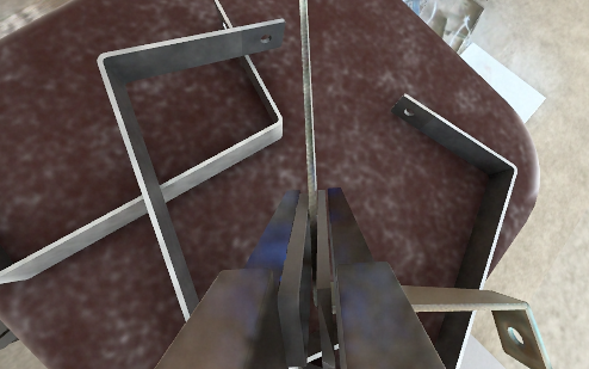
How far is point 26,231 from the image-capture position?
12.7cm

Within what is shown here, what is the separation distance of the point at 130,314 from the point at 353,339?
0.137 meters

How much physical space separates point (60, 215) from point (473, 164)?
0.750ft

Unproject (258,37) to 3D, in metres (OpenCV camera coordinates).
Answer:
(-0.016, -0.071, 0.123)

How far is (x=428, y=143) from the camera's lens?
145 mm

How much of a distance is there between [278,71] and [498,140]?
0.151 m

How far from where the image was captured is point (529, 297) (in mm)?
511

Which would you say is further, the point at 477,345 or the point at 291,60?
the point at 477,345

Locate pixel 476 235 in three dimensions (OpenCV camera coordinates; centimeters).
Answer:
(10.8, 3.0, 12.8)

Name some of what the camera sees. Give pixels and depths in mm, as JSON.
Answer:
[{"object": "bent bracket", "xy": [509, 313], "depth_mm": 64}]

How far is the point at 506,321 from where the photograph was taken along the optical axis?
0.065 meters

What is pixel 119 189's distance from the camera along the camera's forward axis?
0.434ft

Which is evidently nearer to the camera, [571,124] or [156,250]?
[156,250]

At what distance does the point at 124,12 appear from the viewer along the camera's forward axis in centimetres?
15.4

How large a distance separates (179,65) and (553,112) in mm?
970

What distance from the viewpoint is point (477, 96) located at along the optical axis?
0.154m

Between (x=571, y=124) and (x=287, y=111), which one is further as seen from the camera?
(x=571, y=124)

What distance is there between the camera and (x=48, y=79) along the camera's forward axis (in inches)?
5.66
